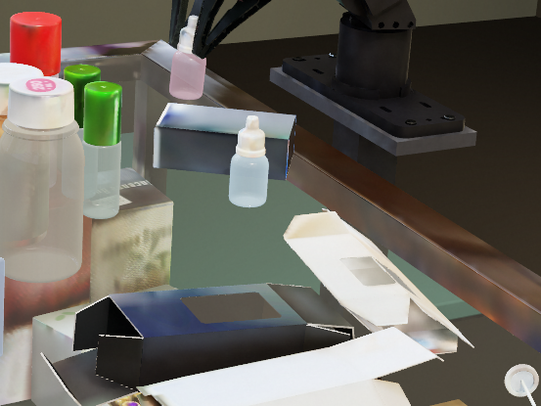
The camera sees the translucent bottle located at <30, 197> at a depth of 1.04 metres.
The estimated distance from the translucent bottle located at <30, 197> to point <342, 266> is 0.20 metres.
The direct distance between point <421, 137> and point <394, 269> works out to 0.28 metres.
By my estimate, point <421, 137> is 1.35 metres from the camera.
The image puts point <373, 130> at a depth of 1.37 metres.
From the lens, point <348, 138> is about 1.44 metres away.
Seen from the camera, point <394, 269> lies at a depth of 1.09 metres.
